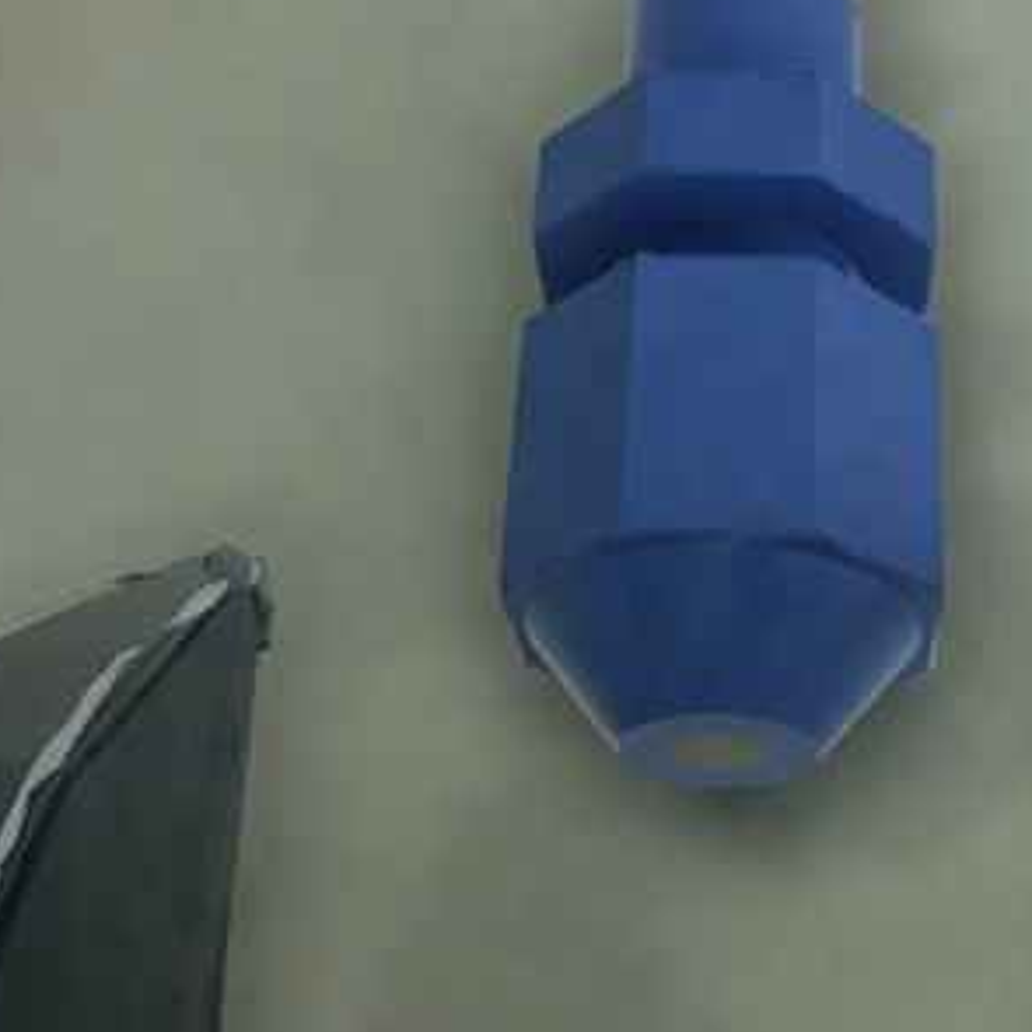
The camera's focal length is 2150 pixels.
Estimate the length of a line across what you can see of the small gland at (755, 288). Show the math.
Real size ~ 2.2 cm
Edges: (542, 288), (930, 288)
Apparent size = 930 - 542 = 388 px
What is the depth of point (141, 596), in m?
0.092
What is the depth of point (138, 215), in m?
0.138
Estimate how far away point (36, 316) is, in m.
0.134
